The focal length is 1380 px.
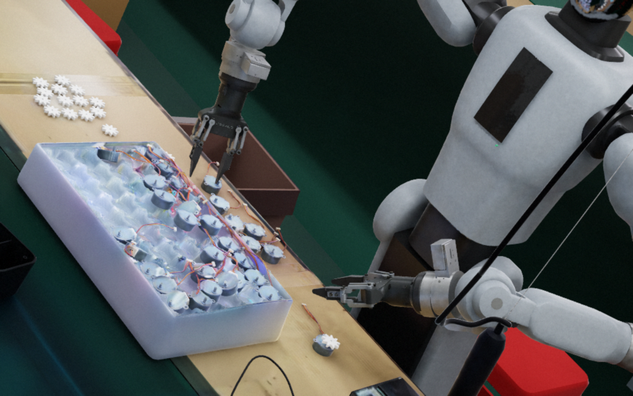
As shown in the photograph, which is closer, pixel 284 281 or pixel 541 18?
pixel 541 18

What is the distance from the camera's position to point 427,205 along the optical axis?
2.47m

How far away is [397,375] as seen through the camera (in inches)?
92.77

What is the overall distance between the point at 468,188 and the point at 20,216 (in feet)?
2.44

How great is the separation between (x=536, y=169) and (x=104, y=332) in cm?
73.8

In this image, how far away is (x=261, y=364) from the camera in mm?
2208

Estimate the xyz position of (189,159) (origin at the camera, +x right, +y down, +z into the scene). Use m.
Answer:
(-0.244, -0.074, 2.647)

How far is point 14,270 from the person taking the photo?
201.2 cm

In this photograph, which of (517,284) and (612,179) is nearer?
(612,179)

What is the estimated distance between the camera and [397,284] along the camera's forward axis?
2.23 metres

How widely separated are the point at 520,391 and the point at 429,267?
80.3 cm

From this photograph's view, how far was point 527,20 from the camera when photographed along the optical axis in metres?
2.25

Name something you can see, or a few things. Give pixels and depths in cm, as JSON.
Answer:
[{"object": "electric screwdriver", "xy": [484, 352], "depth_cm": 203.9}, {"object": "motor", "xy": [214, 226], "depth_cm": 229.7}]

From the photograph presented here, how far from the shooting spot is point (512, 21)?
2261 millimetres

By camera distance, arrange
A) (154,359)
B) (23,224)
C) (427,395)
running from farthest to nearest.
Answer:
(427,395) > (23,224) > (154,359)

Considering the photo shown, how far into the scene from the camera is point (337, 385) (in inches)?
88.73

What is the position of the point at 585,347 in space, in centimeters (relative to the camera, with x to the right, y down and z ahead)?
(42.2, 23.5, 216.5)

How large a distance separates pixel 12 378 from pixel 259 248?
65.6 cm
